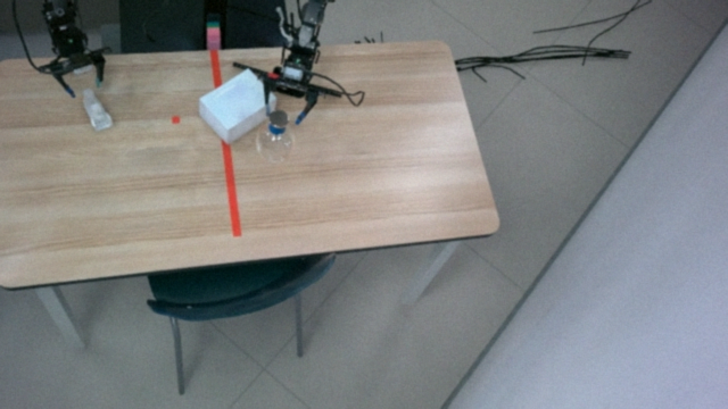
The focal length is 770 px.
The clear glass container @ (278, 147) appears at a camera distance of 1.85 metres.
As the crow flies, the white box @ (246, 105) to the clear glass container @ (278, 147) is 0.14 metres.
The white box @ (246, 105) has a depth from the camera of 1.89 metres.
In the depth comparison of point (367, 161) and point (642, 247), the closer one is point (642, 247).
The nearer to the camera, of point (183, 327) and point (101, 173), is point (101, 173).
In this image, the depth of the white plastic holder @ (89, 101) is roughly 1.88 metres.
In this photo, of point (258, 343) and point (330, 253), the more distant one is point (258, 343).
